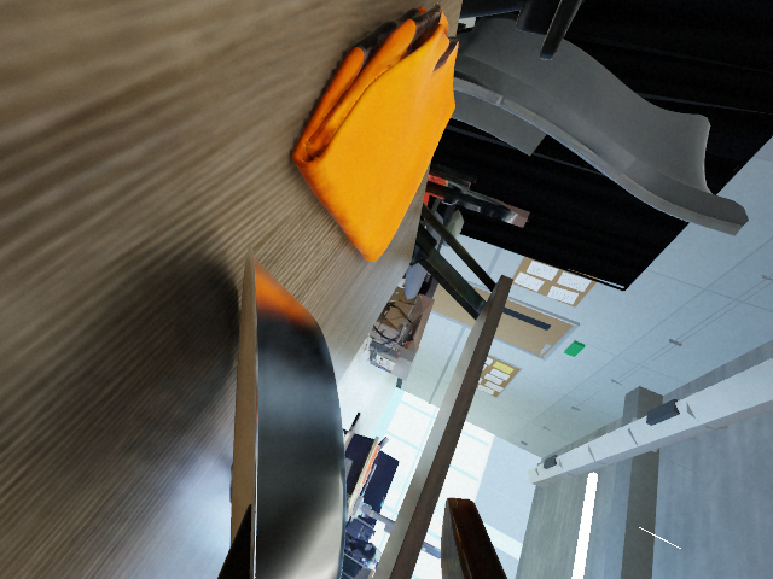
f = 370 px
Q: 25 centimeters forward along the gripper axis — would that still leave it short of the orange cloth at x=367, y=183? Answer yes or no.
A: No
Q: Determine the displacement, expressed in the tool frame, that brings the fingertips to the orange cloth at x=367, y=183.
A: 0.2 centimeters to the right, 10.5 centimeters up, 14.1 centimeters forward
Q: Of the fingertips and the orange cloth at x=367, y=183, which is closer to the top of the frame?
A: The orange cloth at x=367, y=183
